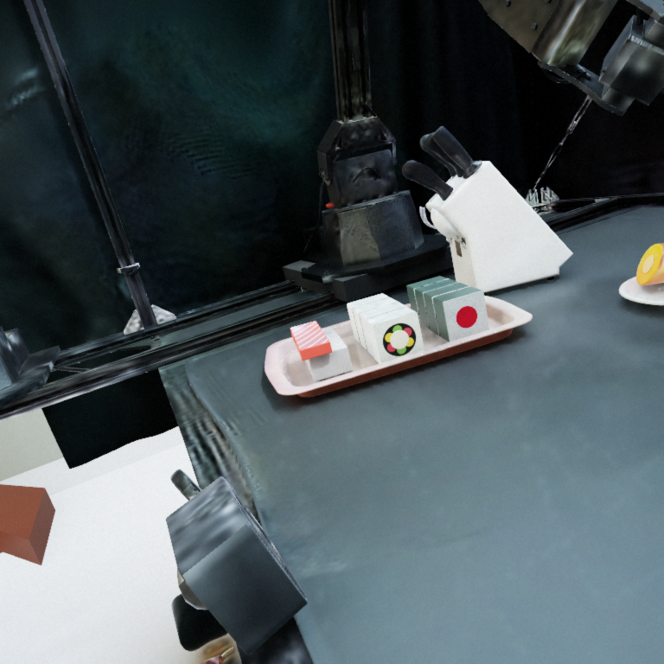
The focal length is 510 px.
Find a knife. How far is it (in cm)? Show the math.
Location: (415, 173)
Edge pixels: (404, 164), (451, 193)
Apparent size = sqrt((451 - 404)^2 + (193 - 164)^2) = 55 px
Physical size ≈ 5.6 cm
Distance = focal length * physical size / apparent size = 510 * 5.6 / 55 = 51.9 cm
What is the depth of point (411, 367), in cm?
40.2
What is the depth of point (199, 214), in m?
0.750
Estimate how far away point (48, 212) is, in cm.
70.6
